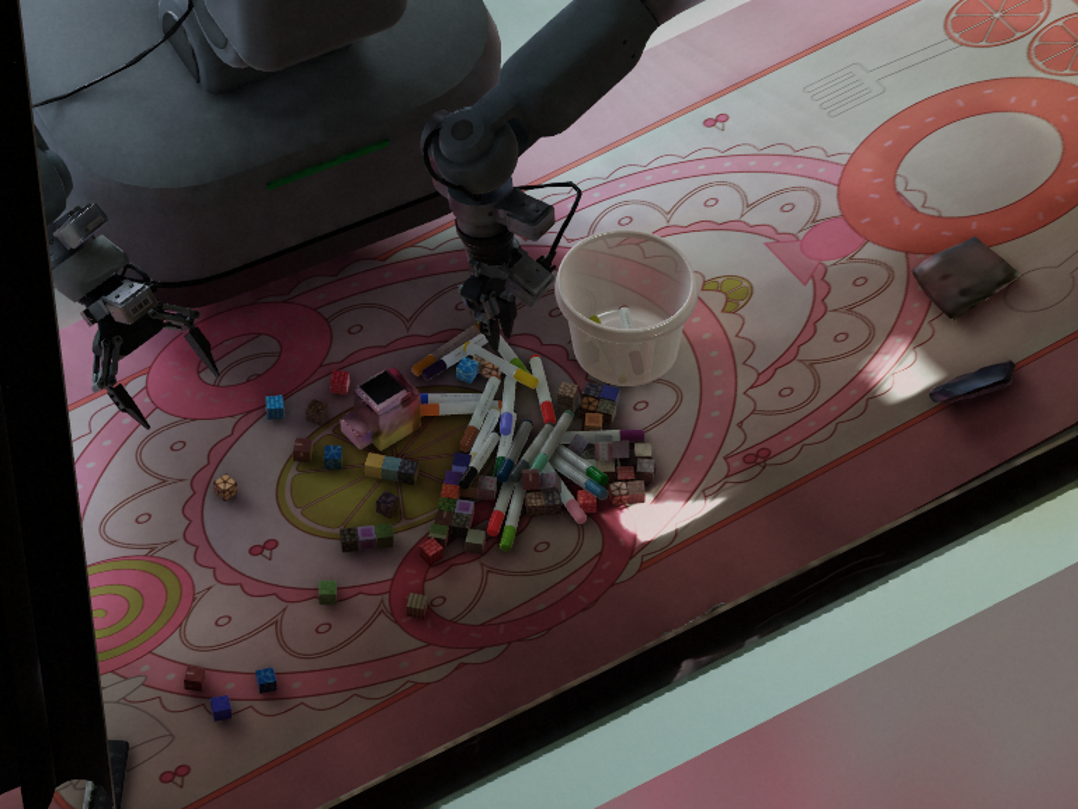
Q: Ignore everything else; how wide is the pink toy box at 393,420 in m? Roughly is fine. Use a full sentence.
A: From the image, the width of the pink toy box at 393,420 is estimated at 0.1 m.
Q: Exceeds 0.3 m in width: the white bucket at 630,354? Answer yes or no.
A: no
